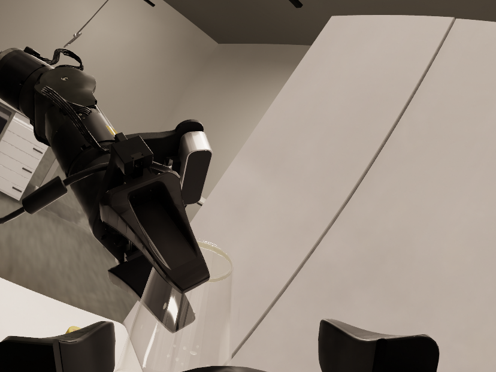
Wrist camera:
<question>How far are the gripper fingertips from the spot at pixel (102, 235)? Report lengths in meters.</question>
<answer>I estimate 0.142 m.</answer>
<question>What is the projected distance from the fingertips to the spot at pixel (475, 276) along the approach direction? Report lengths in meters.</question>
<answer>It's 0.249 m.</answer>
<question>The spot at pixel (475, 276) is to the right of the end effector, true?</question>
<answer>Yes</answer>
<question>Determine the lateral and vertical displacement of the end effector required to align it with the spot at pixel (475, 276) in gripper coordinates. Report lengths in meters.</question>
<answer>Go 0.348 m right and 0.044 m down.</answer>
